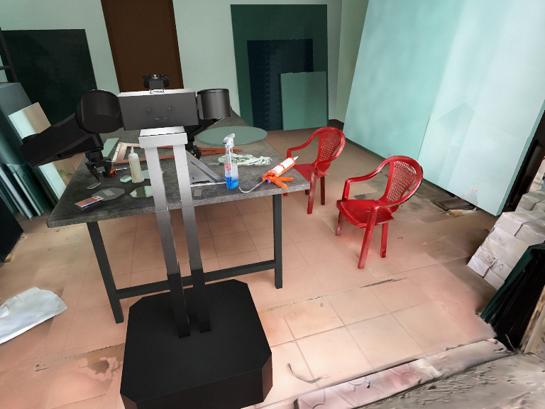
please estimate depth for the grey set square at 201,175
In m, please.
roughly 1.78 m
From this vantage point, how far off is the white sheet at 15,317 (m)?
roughly 2.03 m
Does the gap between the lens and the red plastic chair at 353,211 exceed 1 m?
yes
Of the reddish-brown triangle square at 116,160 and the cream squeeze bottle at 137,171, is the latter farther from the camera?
no
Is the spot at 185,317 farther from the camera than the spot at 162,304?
no
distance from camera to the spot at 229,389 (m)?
roughly 1.39 m
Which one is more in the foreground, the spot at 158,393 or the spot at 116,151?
the spot at 158,393
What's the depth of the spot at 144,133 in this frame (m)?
roughly 1.17 m
